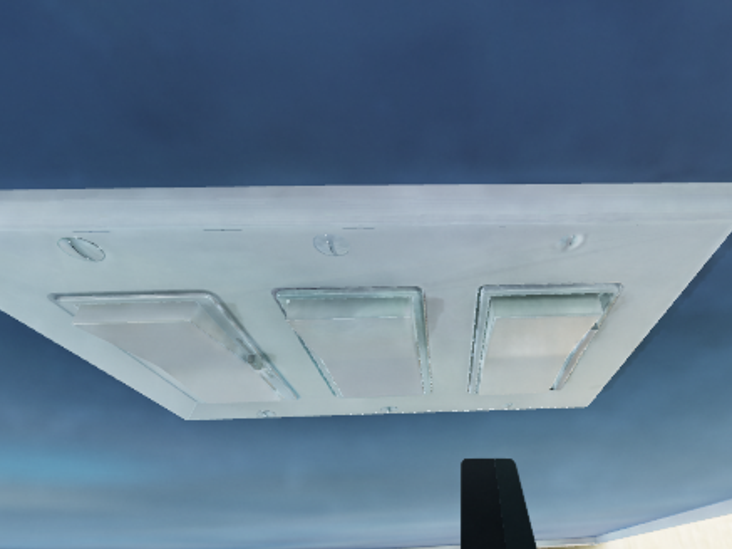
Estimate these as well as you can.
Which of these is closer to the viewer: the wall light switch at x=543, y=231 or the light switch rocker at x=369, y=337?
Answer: The wall light switch, I think.
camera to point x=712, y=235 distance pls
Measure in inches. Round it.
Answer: 3 inches from the camera.
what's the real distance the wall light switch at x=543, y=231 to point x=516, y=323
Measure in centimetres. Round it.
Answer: ~3 centimetres
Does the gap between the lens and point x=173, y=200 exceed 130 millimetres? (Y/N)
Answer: N
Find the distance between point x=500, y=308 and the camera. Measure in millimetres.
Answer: Roughly 89 millimetres.
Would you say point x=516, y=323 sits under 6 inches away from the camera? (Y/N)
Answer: Y
